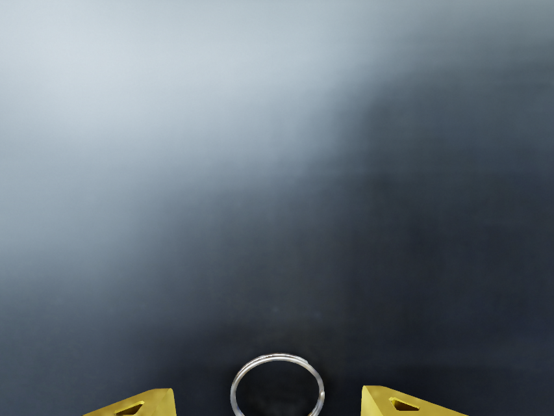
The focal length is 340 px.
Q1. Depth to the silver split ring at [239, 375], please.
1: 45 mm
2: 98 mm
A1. 2

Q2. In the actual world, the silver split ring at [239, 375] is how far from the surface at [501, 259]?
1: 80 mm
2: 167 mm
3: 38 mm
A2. 1

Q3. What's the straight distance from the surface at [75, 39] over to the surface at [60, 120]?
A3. 20 mm

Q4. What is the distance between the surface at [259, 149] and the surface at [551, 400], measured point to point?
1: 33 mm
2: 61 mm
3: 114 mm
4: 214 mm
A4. 3

